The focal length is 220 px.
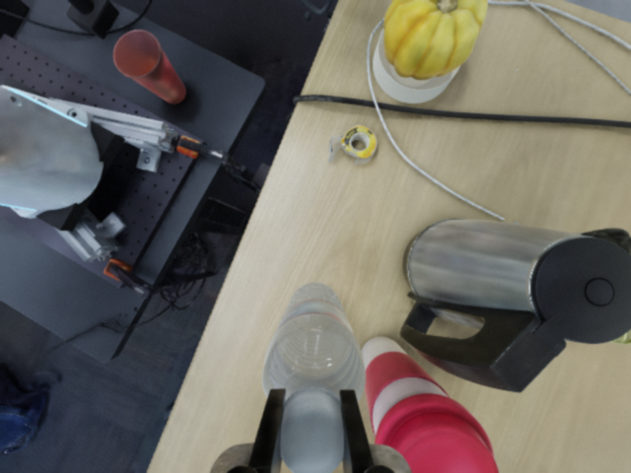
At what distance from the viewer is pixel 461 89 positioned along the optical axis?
353 mm

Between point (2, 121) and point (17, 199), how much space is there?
0.106 meters

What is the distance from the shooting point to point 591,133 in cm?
34.5

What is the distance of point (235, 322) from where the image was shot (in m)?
0.349

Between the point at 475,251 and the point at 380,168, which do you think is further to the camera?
the point at 380,168

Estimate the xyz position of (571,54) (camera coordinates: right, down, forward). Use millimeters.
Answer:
(414, -294, 350)

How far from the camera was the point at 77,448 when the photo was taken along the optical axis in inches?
45.84

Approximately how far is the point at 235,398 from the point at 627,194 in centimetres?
69.7

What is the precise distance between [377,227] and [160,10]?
72.82 inches

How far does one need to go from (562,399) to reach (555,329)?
325 millimetres

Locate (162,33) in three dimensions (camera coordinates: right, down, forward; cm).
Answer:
(-29.7, -39.5, 42.0)

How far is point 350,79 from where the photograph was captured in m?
0.358

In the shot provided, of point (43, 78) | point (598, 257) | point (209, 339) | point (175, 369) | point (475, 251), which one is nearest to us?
point (598, 257)

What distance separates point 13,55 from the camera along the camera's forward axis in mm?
414

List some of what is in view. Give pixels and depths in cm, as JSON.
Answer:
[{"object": "clear water bottle", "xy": [316, 359], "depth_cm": 11.4}, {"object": "small tape dispenser", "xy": [358, 132], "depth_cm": 33.5}, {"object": "red cup", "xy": [132, 54], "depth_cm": 35.0}]

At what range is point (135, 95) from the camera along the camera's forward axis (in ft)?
1.365

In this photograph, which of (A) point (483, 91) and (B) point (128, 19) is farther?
(B) point (128, 19)

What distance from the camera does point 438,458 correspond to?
16.5 centimetres
